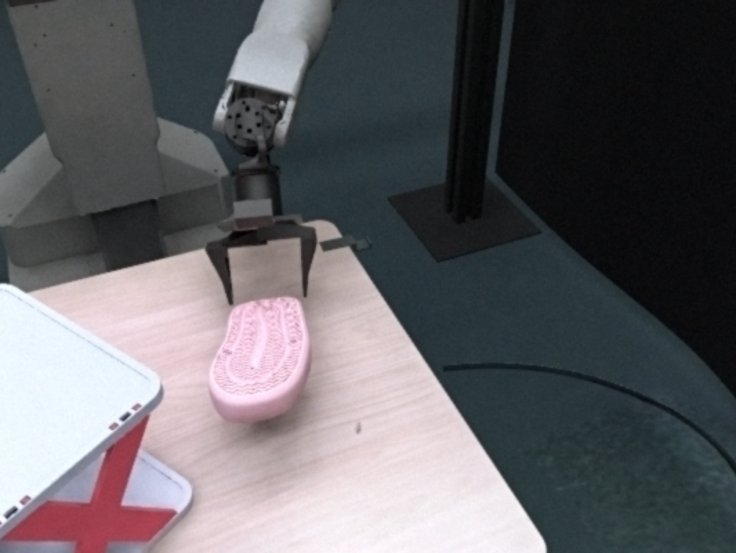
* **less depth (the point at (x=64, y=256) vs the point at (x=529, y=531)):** the point at (x=529, y=531)
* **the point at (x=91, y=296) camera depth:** 101 cm
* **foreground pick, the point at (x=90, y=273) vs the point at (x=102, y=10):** the point at (x=102, y=10)
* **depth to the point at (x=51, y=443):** 62 cm
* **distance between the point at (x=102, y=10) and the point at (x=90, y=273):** 59 cm
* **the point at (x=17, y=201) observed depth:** 157 cm
